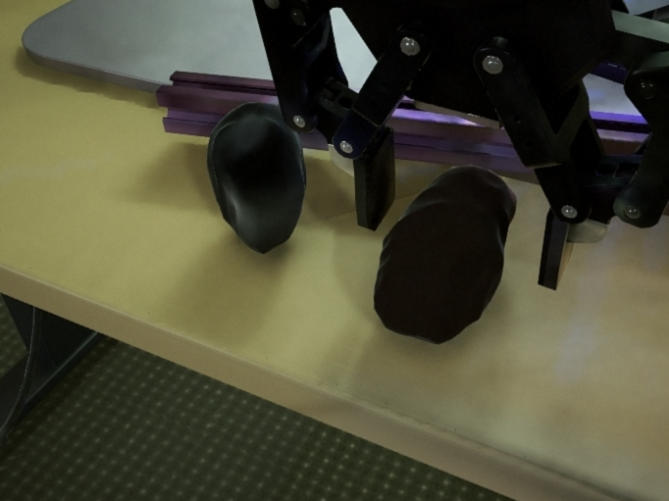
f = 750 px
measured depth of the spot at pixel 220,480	1.128 m.
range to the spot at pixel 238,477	1.130 m.
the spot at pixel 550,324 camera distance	0.298 m.
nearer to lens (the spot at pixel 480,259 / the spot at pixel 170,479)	The spot at pixel 480,259.
